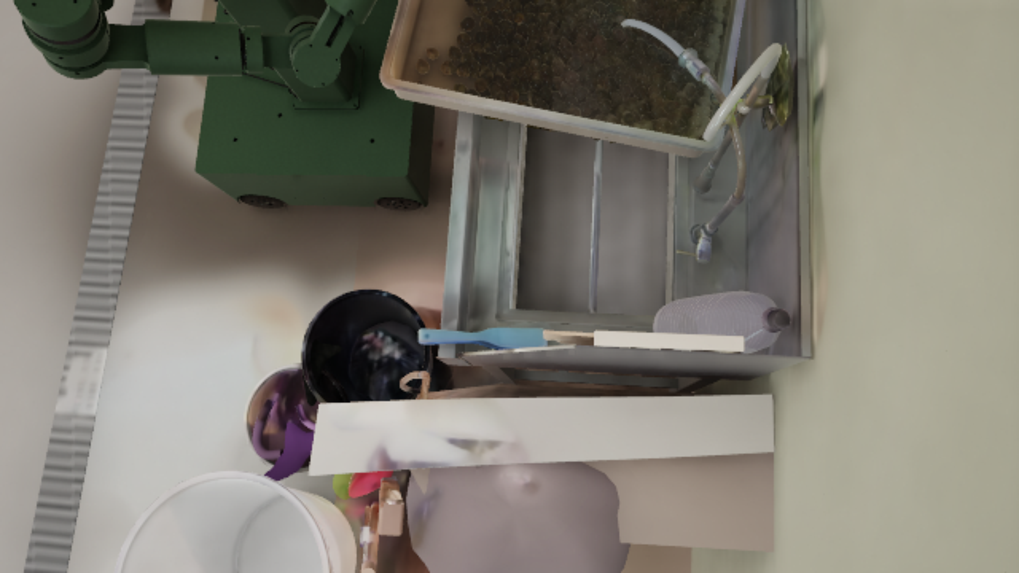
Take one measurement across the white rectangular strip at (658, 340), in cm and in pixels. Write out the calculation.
Physical size ≈ 27.0 cm
Edges: (543, 335), (743, 345)
Size in pixels = √((743 − 543)² + (345 − 335)²) = 200 px
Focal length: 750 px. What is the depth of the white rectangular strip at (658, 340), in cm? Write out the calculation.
Depth = focal length × physical size ÷ size in pixels = 750 × 27.0 ÷ 200 = 101.2 cm
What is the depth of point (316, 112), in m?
1.973
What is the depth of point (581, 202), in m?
1.582
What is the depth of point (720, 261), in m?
1.380
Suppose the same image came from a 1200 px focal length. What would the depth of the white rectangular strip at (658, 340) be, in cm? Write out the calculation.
Depth = focal length × physical size ÷ size in pixels = 1200 × 27.0 ÷ 200 = 162.0 cm
